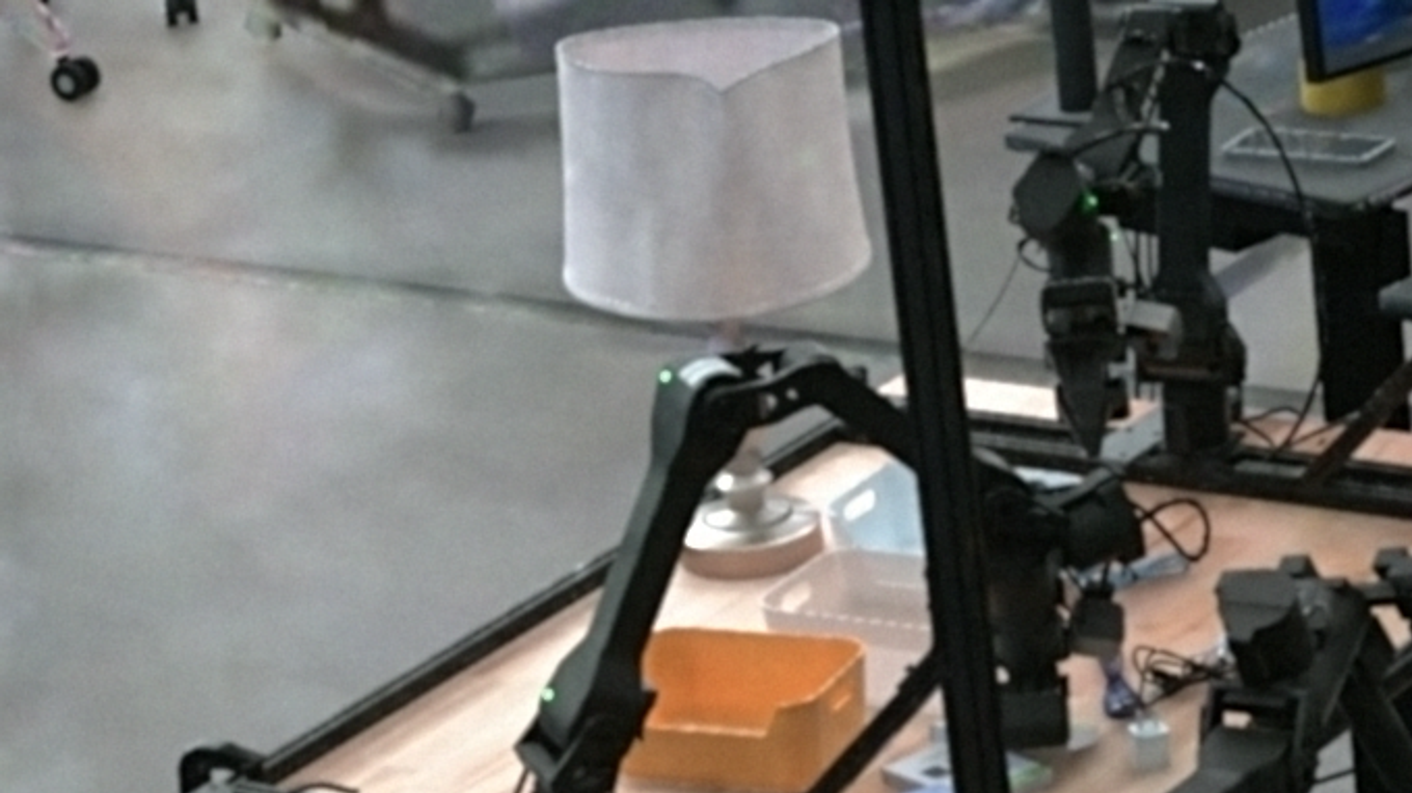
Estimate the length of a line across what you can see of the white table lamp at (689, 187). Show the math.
Actual size ~ 24.4 cm
Endpoints: (565, 195), (855, 177)
Size in the image = sqrt((855 - 565)**2 + (195 - 177)**2) = 291 px
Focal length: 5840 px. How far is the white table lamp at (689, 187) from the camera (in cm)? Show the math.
Distance from the camera = focal length * actual size / size in the image = 5840 * 24.4 / 291 = 489.7 cm
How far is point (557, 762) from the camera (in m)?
4.44
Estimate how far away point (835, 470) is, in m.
5.25
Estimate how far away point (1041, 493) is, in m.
4.50
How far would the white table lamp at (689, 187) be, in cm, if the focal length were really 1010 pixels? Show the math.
Distance from the camera = focal length * actual size / size in the image = 1010 * 24.4 / 291 = 84.7 cm
